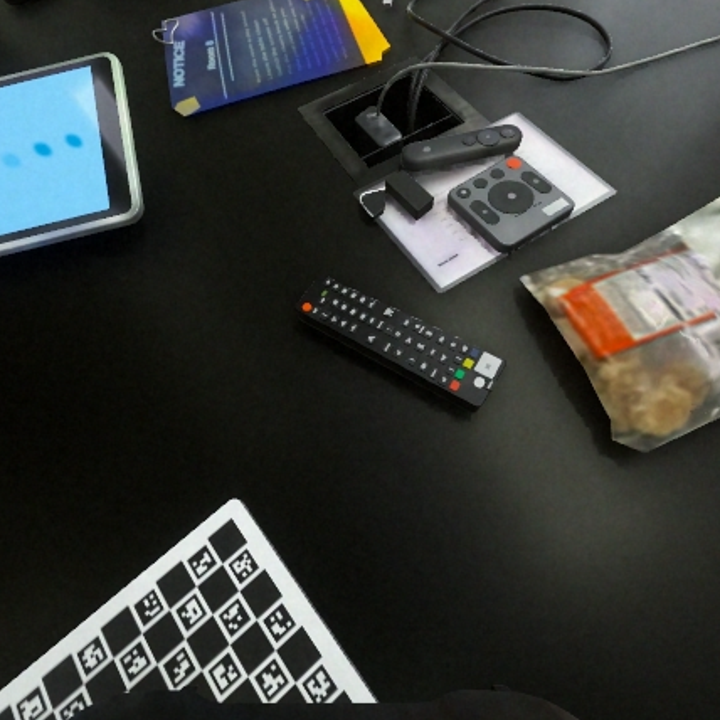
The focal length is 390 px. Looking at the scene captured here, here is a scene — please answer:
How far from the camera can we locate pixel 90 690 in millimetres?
224

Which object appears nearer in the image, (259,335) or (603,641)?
(603,641)

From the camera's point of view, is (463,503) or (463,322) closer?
(463,503)

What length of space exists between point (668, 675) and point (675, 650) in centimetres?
1.4

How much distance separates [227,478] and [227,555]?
0.052m

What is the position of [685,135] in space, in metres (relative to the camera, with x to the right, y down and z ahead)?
(0.314, -0.217, 0.393)

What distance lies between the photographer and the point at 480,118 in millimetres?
423

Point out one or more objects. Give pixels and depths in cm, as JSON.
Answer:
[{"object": "white tablet", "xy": [12, 172], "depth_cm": 36.7}, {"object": "black remote", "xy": [465, 375], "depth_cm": 27.9}, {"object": "plastic bag", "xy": [668, 362], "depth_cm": 25.1}, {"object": "slim remote", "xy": [453, 155], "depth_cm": 38.3}, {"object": "square remote control", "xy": [503, 216], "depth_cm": 34.7}, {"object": "blue rectangular document", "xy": [303, 17], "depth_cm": 53.0}]

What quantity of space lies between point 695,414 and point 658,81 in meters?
0.386

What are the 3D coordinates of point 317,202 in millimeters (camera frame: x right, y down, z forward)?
(-43, -154, 390)

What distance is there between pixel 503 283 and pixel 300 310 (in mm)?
171

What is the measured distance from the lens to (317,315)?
0.310 m

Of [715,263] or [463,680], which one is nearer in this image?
[463,680]

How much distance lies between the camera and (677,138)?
1.285 feet

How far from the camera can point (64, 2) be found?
61.2 centimetres

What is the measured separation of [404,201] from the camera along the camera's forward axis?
0.365 meters

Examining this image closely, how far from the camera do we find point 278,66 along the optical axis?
0.487 metres

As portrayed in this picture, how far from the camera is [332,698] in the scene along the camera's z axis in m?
0.215
